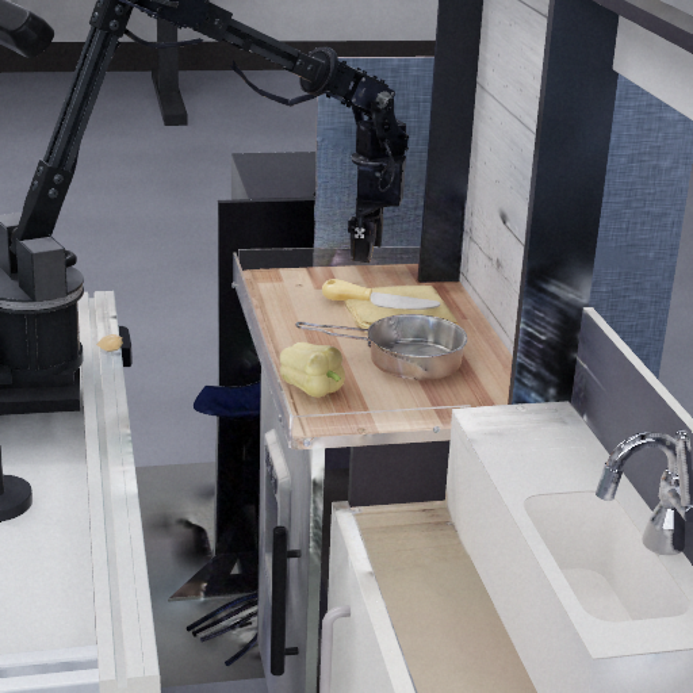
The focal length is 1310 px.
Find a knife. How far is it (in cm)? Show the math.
Location: (387, 301)
Endpoints: (322, 287), (439, 305)
Size in pixels = sqrt((439 - 322)**2 + (305 - 287)**2) = 118 px
Actual size ~ 13.2 cm
Distance from the camera = focal length * actual size / size in pixels = 1310 * 13.2 / 118 = 146.5 cm
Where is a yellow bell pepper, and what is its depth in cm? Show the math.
Location: (305, 370)
Endpoints: (280, 370), (345, 370)
Size in pixels = 345 - 280 = 65 px
Actual size ~ 6.3 cm
Distance from the camera = focal length * actual size / size in pixels = 1310 * 6.3 / 65 = 127.0 cm
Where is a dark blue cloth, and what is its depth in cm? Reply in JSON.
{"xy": [210, 402], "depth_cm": 177.9}
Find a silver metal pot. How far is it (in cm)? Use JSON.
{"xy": [414, 336], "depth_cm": 135.9}
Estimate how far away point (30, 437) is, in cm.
123.1
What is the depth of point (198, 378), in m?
2.434
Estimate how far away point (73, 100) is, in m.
1.155
